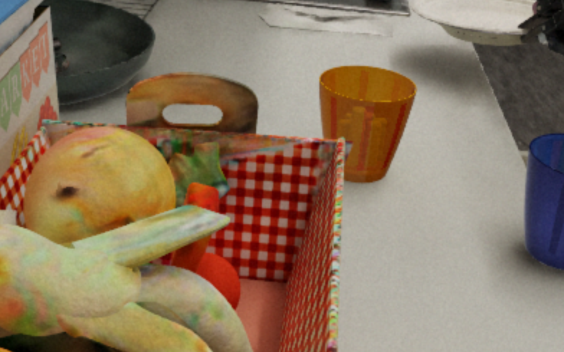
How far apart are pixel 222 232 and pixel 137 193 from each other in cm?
12.7

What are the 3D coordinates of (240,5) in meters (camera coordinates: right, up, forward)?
(-0.055, 0.228, 1.123)

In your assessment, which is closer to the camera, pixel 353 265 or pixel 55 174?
pixel 55 174

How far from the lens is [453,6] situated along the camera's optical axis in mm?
998

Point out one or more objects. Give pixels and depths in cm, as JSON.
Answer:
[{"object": "folded cloth", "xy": [367, 23], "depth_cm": 108.7}, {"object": "paper plate", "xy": [474, 10], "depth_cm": 100.0}, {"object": "orange plastic cup", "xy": [371, 94], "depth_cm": 72.1}, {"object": "toy banana", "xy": [189, 311], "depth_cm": 39.3}]

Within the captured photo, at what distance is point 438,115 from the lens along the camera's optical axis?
0.84m

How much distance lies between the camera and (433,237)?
62.7cm

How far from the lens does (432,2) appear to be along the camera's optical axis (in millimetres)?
984

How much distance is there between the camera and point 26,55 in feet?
1.61

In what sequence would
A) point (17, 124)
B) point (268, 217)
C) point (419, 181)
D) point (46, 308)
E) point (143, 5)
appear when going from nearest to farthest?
1. point (46, 308)
2. point (17, 124)
3. point (268, 217)
4. point (419, 181)
5. point (143, 5)

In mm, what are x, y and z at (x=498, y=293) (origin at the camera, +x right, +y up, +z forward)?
(147, -80, 568)

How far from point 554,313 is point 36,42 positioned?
37.2cm

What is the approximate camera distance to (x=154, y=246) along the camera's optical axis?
1.267 feet

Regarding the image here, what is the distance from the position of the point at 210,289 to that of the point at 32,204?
0.338 feet

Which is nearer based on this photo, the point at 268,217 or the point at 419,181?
the point at 268,217

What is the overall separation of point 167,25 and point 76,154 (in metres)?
0.62

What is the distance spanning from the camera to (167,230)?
0.39 meters

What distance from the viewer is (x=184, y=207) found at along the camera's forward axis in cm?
40.8
